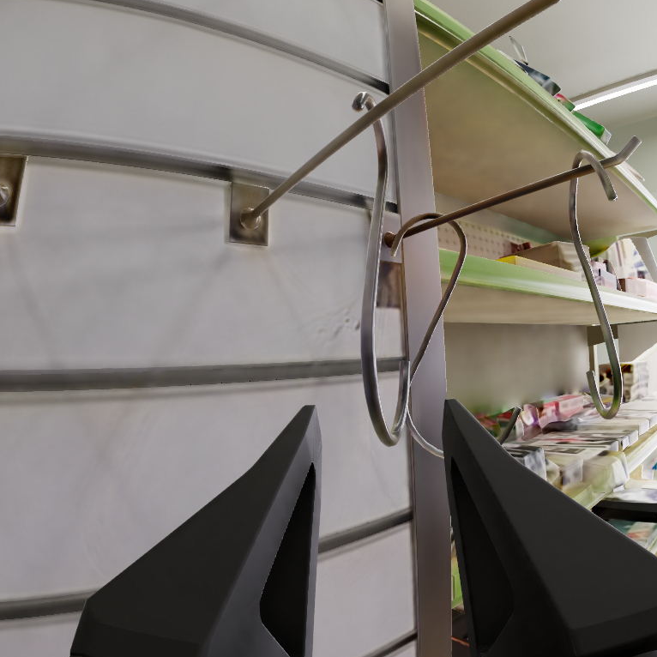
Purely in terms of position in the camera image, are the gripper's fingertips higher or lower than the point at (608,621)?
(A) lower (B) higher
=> (B) higher
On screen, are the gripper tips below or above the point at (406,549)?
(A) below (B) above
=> (B) above
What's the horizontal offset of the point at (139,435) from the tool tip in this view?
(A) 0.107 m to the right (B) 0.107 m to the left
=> (B) 0.107 m to the left
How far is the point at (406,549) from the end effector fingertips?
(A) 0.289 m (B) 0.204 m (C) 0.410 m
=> (B) 0.204 m
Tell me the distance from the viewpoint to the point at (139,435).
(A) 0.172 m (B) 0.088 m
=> (A) 0.172 m
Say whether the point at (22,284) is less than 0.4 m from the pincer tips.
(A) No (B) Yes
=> (B) Yes
